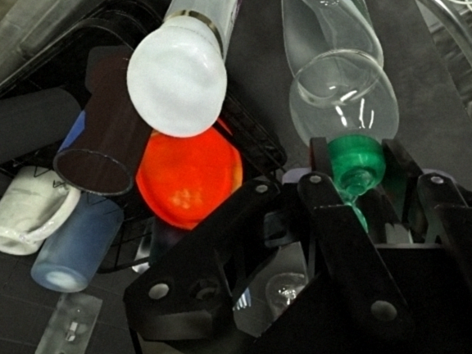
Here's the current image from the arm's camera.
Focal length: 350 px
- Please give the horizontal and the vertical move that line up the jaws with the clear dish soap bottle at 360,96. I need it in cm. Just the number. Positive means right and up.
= (0.3, 2.7)
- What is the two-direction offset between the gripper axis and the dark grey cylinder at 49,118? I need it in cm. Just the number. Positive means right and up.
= (-26.2, -4.6)
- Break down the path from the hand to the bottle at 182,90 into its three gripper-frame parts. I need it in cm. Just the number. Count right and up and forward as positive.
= (-8.3, 2.5, 2.1)
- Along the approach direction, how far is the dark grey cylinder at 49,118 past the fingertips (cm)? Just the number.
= 17.0
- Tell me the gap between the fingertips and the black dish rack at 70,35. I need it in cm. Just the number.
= 22.6
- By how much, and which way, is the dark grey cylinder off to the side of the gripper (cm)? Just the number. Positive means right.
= -26.2
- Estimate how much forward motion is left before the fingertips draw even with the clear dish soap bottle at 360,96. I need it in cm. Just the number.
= 0.6
